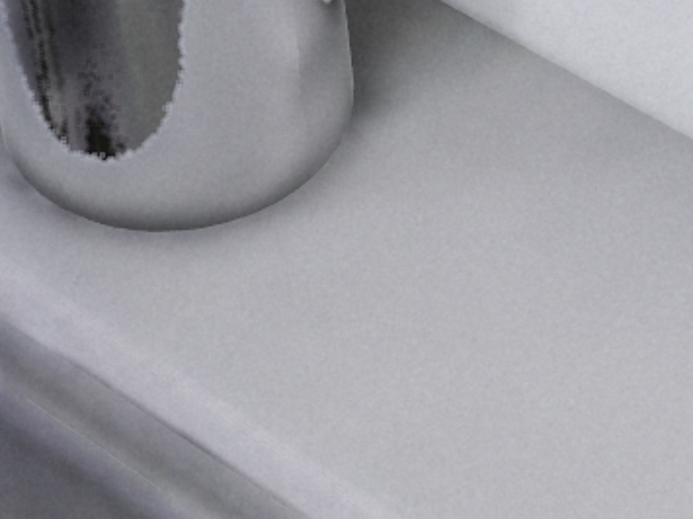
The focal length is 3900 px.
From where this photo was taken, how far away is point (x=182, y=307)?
63.8 centimetres

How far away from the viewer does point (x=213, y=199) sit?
64.5 centimetres

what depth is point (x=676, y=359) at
62.4 centimetres

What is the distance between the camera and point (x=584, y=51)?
66.2 centimetres

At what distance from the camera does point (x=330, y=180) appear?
65.5 centimetres

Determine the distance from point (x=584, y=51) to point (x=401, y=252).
5.0 centimetres

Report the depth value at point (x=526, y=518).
60.4 centimetres

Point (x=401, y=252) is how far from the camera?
64.3 centimetres

